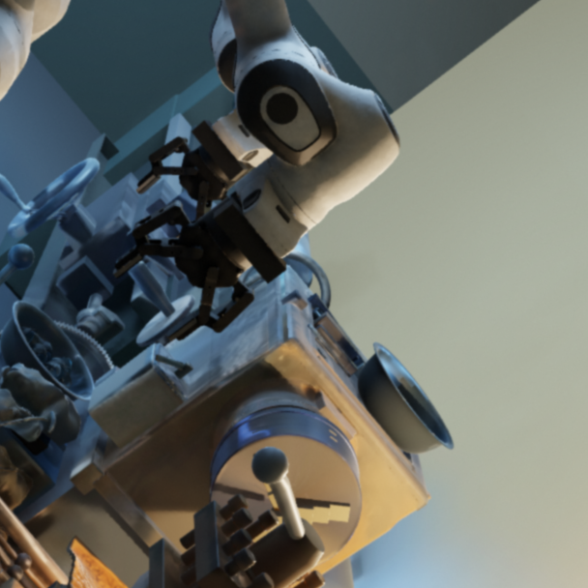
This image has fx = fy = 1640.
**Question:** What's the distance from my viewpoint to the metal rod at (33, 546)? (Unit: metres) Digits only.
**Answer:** 2.42

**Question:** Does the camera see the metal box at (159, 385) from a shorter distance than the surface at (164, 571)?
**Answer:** No

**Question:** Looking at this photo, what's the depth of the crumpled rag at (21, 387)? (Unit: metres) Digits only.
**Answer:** 2.46

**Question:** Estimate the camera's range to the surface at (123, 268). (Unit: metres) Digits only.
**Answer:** 1.76

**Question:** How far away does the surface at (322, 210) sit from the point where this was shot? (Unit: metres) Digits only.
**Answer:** 1.73

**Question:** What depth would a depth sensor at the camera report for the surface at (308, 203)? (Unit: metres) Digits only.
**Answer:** 1.72

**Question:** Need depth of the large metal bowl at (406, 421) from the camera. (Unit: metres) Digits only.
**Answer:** 2.46

